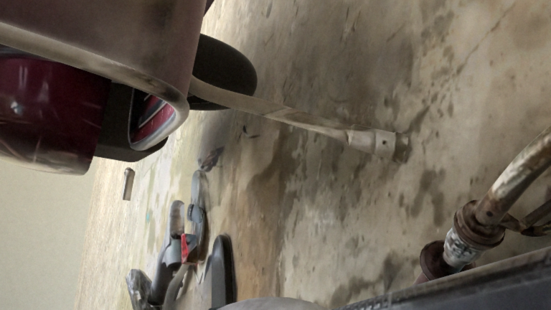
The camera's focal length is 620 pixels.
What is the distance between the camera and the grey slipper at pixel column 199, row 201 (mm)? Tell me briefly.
I'd estimate 1726 millimetres.
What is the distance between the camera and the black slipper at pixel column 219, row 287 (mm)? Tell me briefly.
I'd estimate 1389 millimetres.
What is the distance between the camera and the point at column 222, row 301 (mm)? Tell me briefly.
I'd estimate 1349 millimetres.
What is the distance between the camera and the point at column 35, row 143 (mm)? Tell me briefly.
I'd estimate 1066 millimetres.
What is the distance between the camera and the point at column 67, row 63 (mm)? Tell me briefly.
I'd estimate 441 millimetres.
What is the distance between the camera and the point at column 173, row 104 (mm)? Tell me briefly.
I'd estimate 541 millimetres.
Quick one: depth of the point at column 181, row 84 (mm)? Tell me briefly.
That's 549 millimetres.
